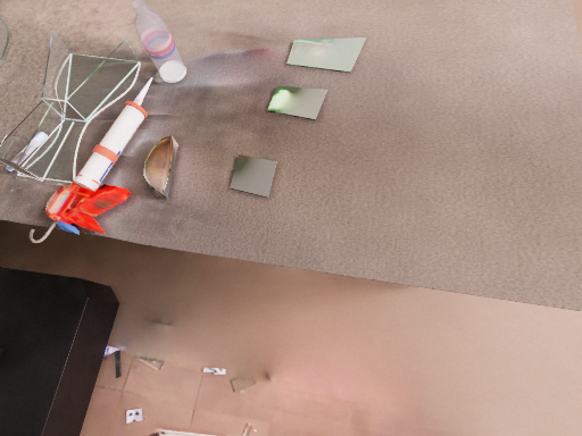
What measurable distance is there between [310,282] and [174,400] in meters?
0.690

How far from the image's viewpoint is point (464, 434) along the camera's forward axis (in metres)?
1.174

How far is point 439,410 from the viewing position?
3.947 feet

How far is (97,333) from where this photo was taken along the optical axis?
4.070ft

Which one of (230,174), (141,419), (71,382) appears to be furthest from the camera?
(141,419)

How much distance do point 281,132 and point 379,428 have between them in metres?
1.104

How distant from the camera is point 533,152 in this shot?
0.727 m

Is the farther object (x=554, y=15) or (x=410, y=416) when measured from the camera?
(x=410, y=416)

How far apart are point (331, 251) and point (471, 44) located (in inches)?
25.83

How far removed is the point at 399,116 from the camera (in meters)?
0.777

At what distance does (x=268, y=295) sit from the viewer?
1.376m

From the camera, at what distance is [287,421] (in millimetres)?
1215

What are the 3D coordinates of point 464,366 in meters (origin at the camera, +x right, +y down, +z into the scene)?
(0.656, 0.561, 1.249)

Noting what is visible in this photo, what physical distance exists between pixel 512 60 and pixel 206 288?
1.280m

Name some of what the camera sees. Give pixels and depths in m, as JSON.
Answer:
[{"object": "brown half-moon block", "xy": [160, 158], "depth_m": 0.722}, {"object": "orange caulking gun", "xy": [80, 210], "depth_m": 0.700}, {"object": "translucent container", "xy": [157, 43], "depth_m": 0.733}, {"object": "grey tile", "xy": [243, 181], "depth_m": 0.731}, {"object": "clear glass assembly", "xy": [52, 141], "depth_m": 0.760}]

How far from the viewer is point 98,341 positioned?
4.109 ft

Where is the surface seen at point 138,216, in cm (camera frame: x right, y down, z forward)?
(-33.4, -0.4, 72.1)

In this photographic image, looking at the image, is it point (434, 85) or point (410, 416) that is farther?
point (410, 416)
